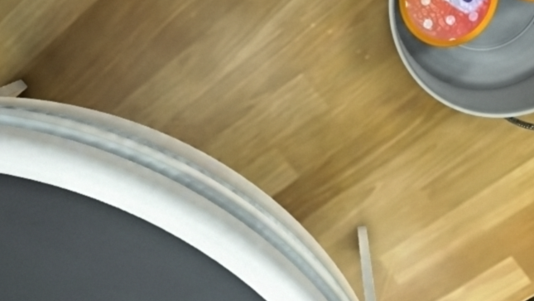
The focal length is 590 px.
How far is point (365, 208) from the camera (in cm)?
40.2
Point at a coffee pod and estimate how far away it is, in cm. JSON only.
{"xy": [438, 13], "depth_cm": 30.7}
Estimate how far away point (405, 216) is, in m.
0.404
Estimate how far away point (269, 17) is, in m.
0.355
